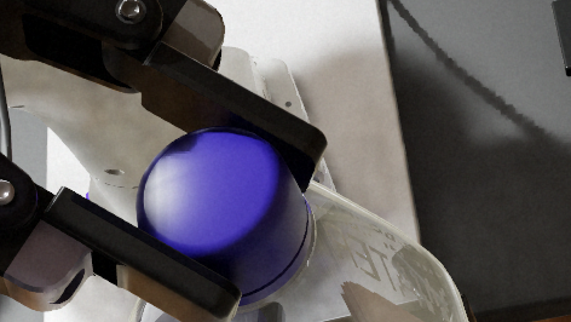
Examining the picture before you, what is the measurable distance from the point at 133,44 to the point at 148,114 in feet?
1.765

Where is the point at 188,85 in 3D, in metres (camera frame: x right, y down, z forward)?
(-0.018, -0.014, 0.237)

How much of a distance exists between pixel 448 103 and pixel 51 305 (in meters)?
0.785

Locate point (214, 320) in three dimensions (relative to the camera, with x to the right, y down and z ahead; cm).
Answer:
(-1.3, 2.9, 22.7)

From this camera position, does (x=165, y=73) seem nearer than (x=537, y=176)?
Yes

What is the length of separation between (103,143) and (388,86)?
29.8cm

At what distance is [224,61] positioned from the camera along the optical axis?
3.096 ft

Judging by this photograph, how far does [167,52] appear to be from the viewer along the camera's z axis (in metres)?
0.239

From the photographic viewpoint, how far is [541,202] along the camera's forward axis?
92.0 cm

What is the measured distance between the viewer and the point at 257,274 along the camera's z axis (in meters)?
0.234

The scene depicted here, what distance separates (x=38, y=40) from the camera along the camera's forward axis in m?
0.258

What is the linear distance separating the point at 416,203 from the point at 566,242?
119mm

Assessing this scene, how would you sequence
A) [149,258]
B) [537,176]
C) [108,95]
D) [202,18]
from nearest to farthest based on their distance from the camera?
[149,258], [202,18], [108,95], [537,176]

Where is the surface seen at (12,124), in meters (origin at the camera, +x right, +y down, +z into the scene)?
(-0.242, -0.033, 1.129)

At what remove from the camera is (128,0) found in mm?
238

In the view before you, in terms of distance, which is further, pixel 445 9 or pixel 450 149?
pixel 445 9

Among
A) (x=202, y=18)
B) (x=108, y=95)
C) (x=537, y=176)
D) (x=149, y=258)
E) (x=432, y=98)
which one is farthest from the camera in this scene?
(x=432, y=98)

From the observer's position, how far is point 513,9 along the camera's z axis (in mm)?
1030

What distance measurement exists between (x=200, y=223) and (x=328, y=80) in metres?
0.802

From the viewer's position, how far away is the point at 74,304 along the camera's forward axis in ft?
3.211

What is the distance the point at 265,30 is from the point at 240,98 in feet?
2.772

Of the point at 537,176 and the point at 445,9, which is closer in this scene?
the point at 537,176

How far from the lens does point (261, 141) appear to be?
237 millimetres
